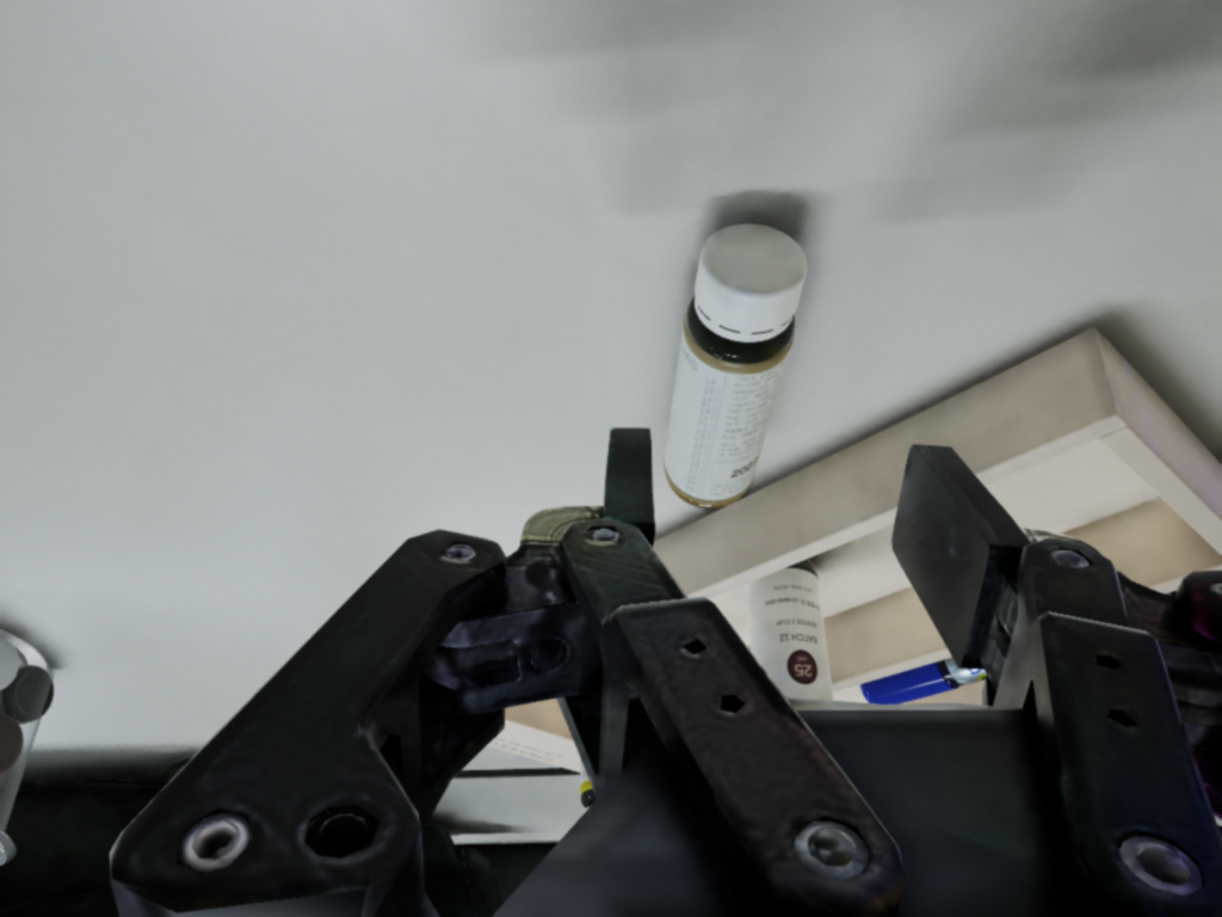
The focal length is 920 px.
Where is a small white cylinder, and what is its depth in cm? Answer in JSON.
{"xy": [730, 406], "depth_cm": 20.6}
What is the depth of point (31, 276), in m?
0.209
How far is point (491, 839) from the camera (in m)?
0.658
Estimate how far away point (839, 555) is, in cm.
30.7
